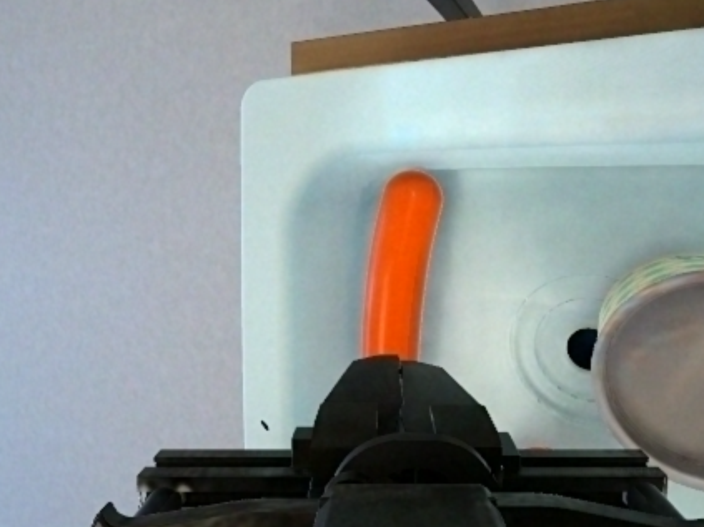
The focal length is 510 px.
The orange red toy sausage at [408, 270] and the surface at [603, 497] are 12.1 centimeters apart.
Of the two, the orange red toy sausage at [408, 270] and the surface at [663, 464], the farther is the orange red toy sausage at [408, 270].
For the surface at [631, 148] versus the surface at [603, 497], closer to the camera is the surface at [603, 497].
